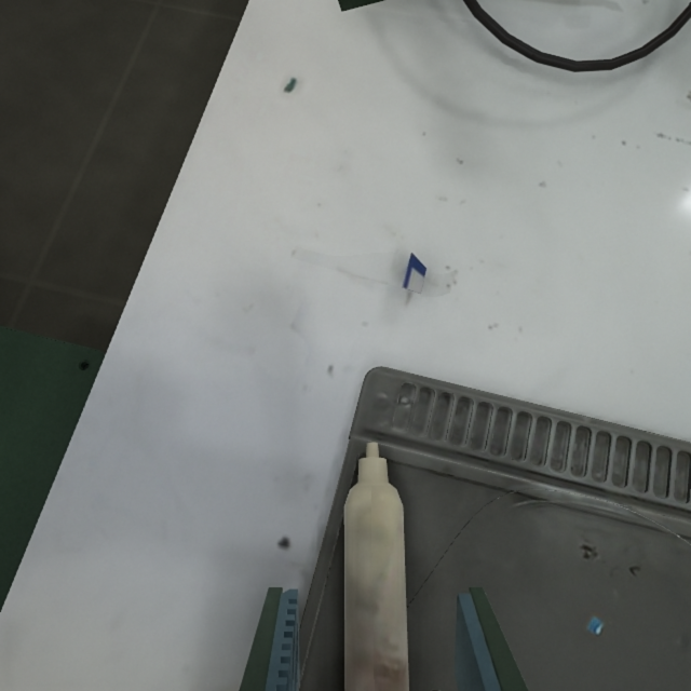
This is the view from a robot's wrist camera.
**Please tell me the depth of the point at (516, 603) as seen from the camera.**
~7.6 inches

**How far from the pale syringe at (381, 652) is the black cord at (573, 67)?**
~8.3 inches

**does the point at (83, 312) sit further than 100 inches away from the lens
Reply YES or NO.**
NO

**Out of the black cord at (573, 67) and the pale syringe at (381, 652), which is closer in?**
the pale syringe

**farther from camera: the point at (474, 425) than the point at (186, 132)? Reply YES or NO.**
NO

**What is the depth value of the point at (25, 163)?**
~43.9 inches

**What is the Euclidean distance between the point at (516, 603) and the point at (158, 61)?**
~48.3 inches

